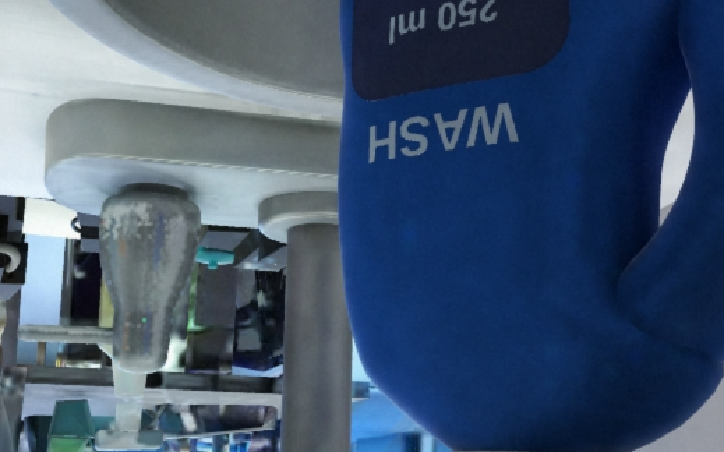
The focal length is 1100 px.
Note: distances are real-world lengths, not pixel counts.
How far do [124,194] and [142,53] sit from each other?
0.057 metres

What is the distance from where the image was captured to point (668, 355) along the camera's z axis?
145 millimetres

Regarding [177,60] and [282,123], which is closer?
[177,60]

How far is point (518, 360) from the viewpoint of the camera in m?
0.151

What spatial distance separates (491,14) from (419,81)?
15 millimetres

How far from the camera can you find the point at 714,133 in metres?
0.147

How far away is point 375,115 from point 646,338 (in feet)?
0.177

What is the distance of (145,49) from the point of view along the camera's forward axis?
0.246m

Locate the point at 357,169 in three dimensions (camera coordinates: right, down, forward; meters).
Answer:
(-0.001, -0.009, 0.171)

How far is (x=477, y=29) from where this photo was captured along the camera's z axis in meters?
0.163

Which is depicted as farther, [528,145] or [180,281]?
[180,281]

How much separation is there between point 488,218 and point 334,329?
150 mm

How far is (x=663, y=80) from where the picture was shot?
6.31 inches

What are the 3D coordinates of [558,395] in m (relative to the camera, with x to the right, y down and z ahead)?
(0.027, 0.023, 0.148)

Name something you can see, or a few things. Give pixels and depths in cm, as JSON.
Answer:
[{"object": "blue detergent bottle", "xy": [585, 339], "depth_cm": 14.7}, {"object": "tap knob", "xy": [163, 250], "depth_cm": 29.1}]

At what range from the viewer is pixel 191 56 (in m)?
0.251

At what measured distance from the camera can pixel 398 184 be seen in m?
0.165

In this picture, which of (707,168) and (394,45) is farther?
(394,45)
